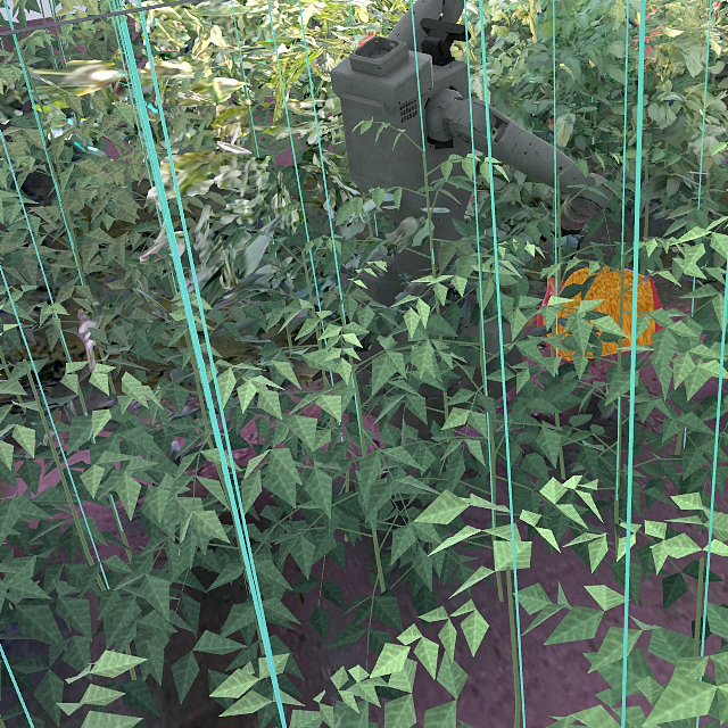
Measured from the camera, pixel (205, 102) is 3.86m away.
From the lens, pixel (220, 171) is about 3.91m away.
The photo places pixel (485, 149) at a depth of 3.48m.
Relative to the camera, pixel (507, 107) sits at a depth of 4.04m.
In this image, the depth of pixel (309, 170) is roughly 4.11m.
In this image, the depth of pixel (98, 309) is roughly 4.03m.
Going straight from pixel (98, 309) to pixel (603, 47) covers 2.00m.
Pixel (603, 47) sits 4.16m from the camera.
